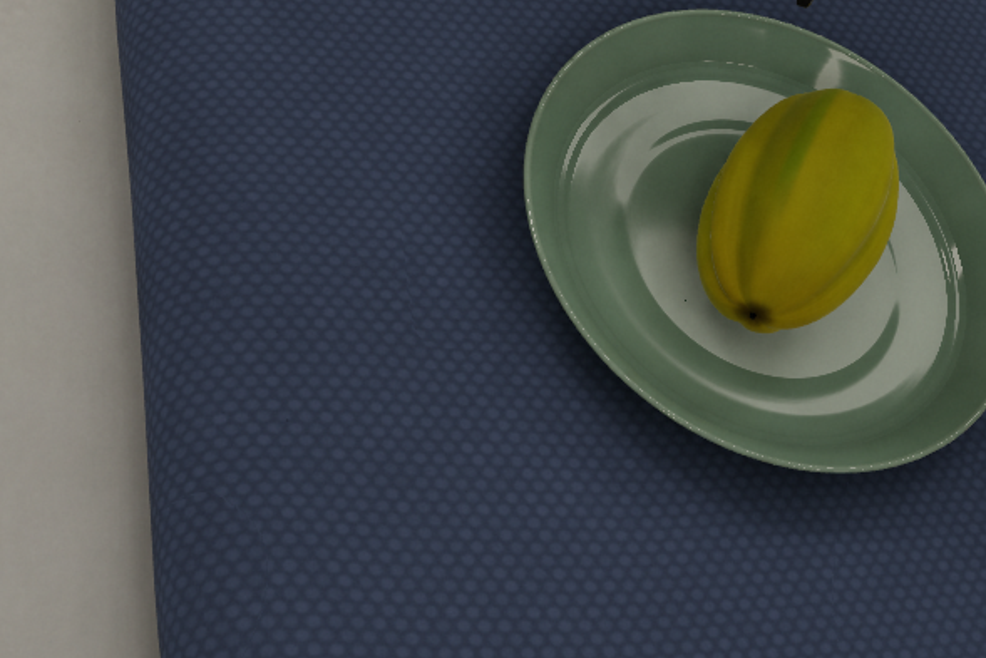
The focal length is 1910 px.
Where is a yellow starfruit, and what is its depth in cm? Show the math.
Position in the image: (836, 205)
Edge pixels: (743, 326), (859, 95)
Span in the image = √((859 - 743)² + (326 - 95)²) = 258 px
Actual span ≈ 9.6 cm
Distance = focal length × actual span / span in the image = 1910 × 9.6 / 258 = 71.1 cm
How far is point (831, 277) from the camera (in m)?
0.656
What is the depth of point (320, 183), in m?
0.665
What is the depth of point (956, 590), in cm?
67.3
